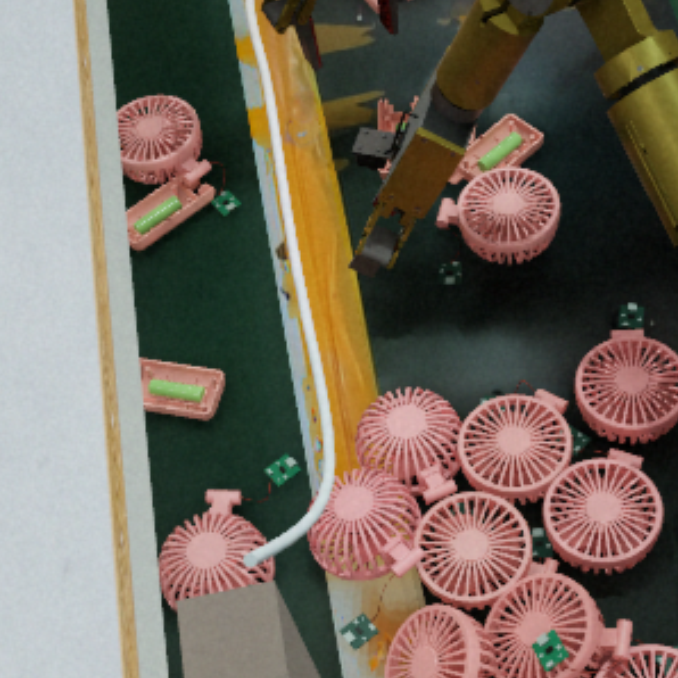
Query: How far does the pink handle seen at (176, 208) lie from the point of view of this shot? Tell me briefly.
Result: Roughly 1.278 m from the viewpoint.
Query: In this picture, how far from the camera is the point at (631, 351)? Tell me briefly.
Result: Close to 1.079 m.
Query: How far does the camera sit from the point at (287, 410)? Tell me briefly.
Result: Looks like 1.147 m.
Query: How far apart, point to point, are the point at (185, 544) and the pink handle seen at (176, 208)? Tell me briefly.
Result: Around 0.378 m, point to point.
